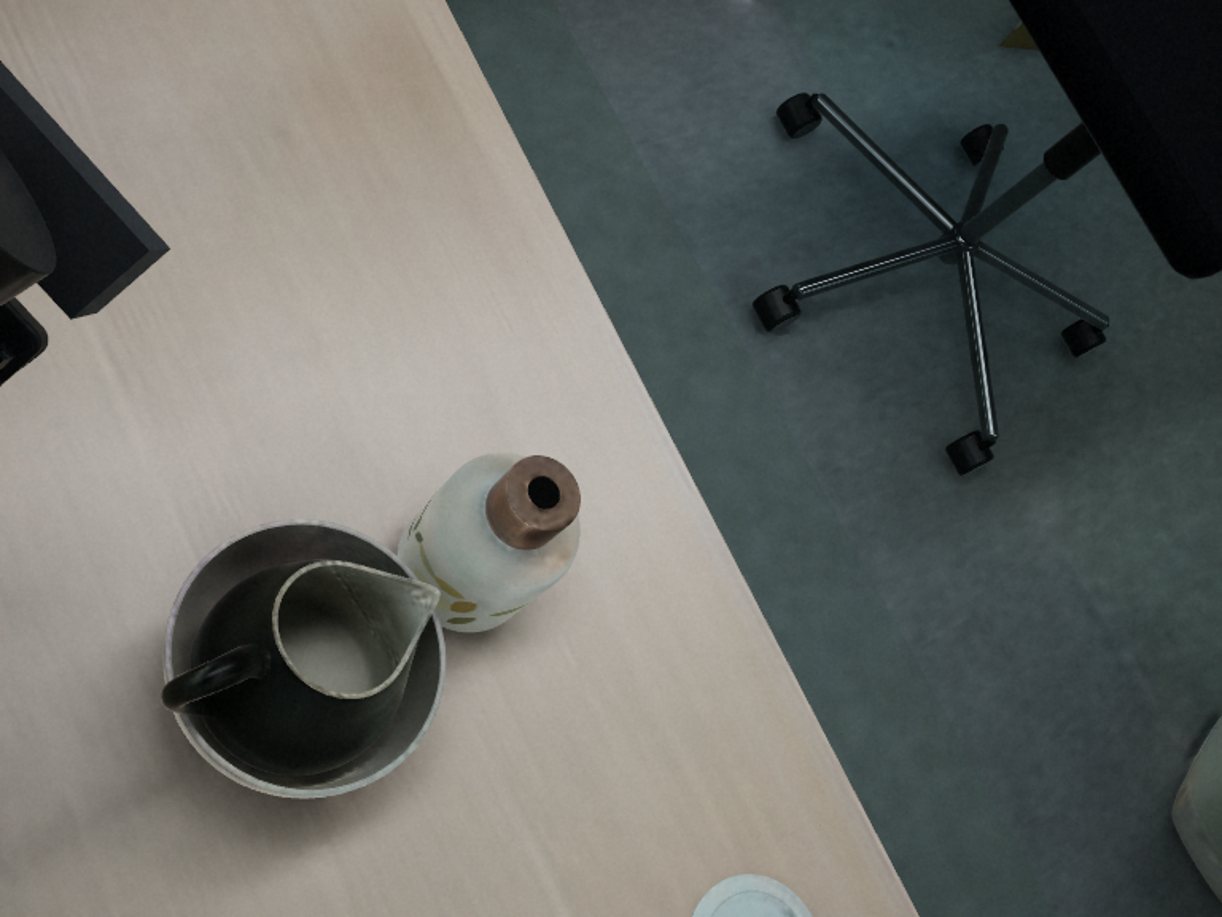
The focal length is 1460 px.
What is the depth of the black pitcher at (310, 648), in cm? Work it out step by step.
Physical span ≈ 9.2 cm
Edge pixels: (242, 762), (360, 565)
Apparent span = sqrt((360 - 242)^2 + (762 - 565)^2) = 230 px
Distance from the camera = focal length * physical span / apparent span = 1460 * 9.2 / 230 = 58.4 cm
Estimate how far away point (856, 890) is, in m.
0.741
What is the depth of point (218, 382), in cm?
69.5
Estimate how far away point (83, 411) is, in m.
0.662
